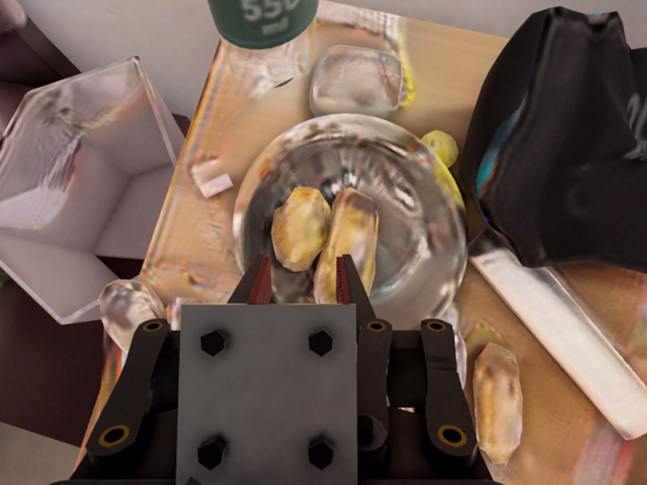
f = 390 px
- Euclidean distance to the open tub at pixel (107, 167) from fingertips: 34.9 cm
- claw tip to the spot at pixel (79, 195) distance: 33.8 cm
- lateral correction for the spot at pixel (539, 331): right
- the wrapped sweet at pixel (491, 392) distance along gripper axis: 0.6 cm
- left or right from the fingertips to the wrapped sweet at pixel (491, 392): right
